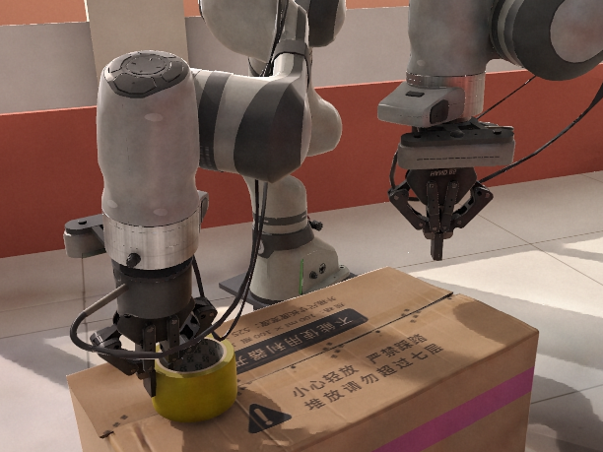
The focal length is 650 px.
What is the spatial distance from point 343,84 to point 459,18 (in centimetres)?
133.7

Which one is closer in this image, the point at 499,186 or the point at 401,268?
the point at 401,268

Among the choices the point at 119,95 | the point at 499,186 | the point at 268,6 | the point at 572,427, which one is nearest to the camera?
the point at 119,95

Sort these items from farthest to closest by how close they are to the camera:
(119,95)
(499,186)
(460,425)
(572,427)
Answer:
(499,186) → (572,427) → (460,425) → (119,95)

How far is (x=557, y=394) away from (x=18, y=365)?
1.051 metres

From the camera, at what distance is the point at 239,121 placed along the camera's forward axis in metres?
0.594

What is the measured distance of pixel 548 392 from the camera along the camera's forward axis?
46.84 inches

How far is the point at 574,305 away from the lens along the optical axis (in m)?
1.489

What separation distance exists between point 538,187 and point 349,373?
5.630ft

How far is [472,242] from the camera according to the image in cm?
184.7

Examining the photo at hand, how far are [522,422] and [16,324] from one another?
1119 mm

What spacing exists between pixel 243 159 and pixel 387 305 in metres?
0.422

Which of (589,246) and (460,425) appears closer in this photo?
(460,425)

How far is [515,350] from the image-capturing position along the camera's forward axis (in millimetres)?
841

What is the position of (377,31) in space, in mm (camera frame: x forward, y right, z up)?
(1971, 232, 592)

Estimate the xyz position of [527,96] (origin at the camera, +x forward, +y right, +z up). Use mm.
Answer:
(2235, 779, 444)

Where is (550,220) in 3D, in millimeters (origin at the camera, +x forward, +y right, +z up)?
(1995, 764, 18)

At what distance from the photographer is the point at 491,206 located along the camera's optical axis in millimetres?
2125

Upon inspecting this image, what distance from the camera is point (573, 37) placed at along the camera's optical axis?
605 millimetres

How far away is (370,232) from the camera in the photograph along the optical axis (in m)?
1.938

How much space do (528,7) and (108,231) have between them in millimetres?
443

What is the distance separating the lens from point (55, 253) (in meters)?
1.860

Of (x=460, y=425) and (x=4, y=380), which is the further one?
(x=4, y=380)
